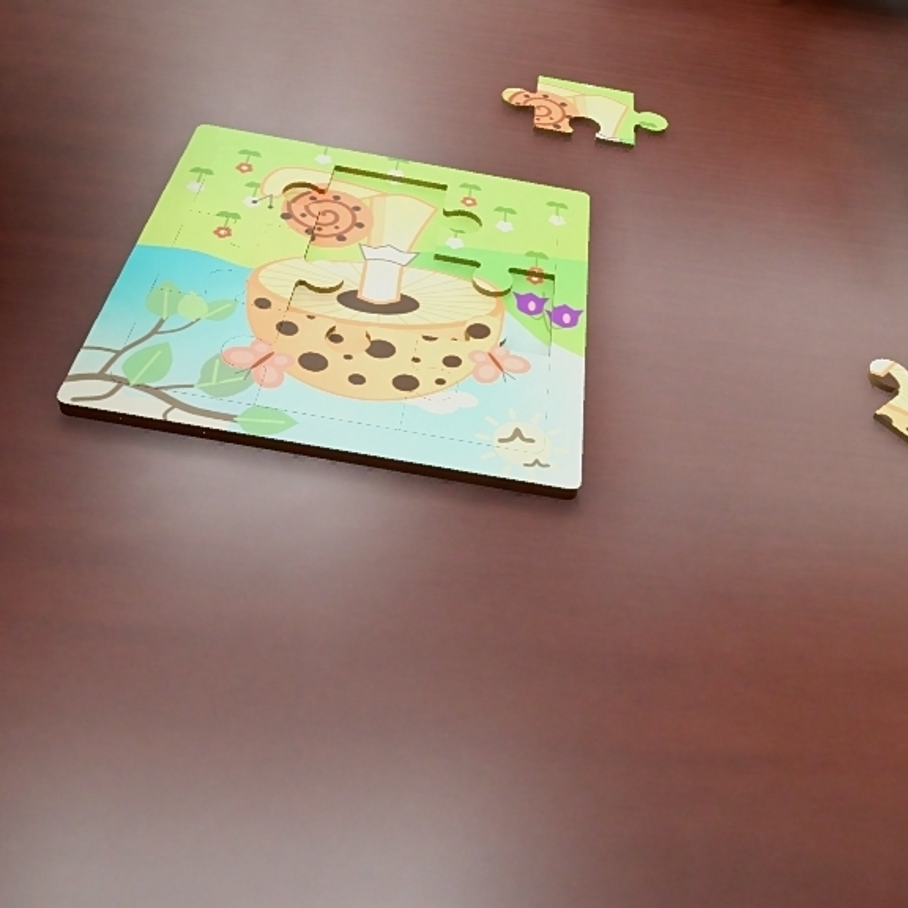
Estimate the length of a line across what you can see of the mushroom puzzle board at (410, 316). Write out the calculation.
Actual size ≈ 14.4 cm
Edges: (123, 267), (584, 346)
Size in pixels = √((584 − 123)² + (346 − 267)²) = 468 px
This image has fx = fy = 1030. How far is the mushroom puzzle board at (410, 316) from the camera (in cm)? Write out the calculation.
Depth = focal length × actual size / size in pixels = 1030 × 14.4 / 468 = 31.7 cm
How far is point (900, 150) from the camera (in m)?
0.444
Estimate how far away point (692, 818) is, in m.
0.229
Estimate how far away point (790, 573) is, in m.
0.280
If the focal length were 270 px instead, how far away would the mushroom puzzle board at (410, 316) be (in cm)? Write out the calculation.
Depth = focal length × actual size / size in pixels = 270 × 14.4 / 468 = 8.3 cm
